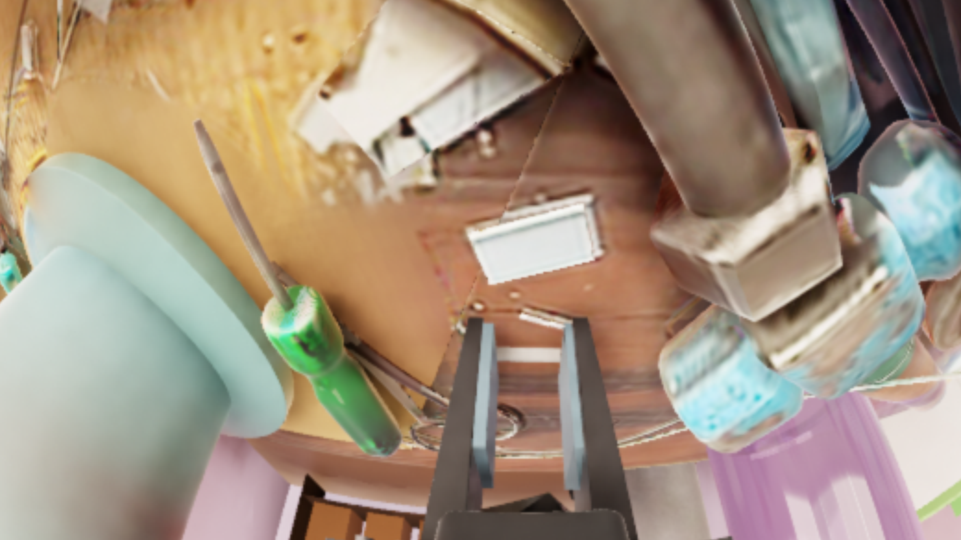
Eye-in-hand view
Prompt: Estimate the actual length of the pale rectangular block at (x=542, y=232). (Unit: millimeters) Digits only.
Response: 26

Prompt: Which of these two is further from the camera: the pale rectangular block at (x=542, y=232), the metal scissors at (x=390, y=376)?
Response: metal scissors

